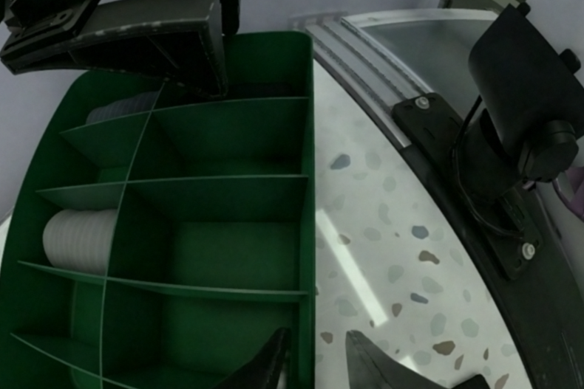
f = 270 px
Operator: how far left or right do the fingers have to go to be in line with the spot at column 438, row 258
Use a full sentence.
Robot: The left-right offset of the spot at column 438, row 258 with respect to the end effector is 102 mm right.
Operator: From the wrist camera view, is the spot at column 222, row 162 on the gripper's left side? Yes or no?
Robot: yes
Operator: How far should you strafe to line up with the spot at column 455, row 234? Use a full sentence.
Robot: For the fingers to line up with the spot at column 455, row 234, the hand should shift 122 mm right.
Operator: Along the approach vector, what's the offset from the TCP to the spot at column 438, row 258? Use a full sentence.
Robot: In the pointing direction, the distance still to close between the jaws and the spot at column 438, row 258 is 84 mm.
